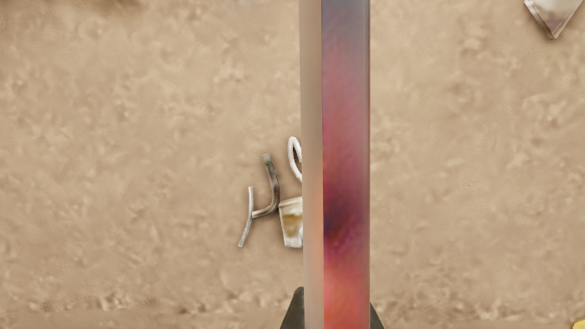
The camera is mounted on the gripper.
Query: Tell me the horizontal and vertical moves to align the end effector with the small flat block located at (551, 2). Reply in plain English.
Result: 23.1 cm to the right and 10.6 cm up.
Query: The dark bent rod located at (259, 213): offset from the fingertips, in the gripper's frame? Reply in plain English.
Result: Shift 7.5 cm to the left, 10.9 cm down and 19.4 cm forward.
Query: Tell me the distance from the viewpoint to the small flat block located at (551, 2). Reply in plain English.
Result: 28.2 cm from the camera.
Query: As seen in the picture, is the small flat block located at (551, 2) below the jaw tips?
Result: No.
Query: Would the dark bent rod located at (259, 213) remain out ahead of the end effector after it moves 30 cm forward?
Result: no
